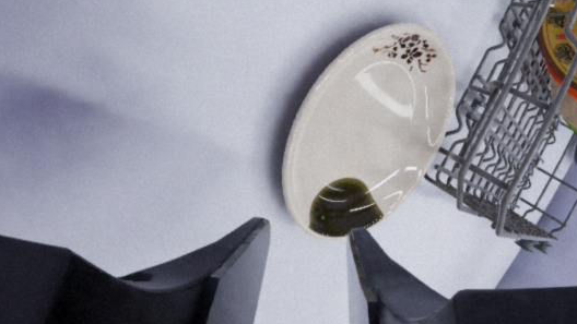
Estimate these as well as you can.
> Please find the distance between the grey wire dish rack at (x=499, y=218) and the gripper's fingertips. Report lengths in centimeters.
roughly 15.4 cm
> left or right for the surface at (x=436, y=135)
right
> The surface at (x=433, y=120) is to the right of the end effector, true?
yes
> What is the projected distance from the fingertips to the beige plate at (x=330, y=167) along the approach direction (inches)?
roughly 3.7 in
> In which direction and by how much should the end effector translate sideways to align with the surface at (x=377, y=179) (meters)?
right by 0.034 m
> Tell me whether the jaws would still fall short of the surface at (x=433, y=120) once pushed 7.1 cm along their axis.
yes
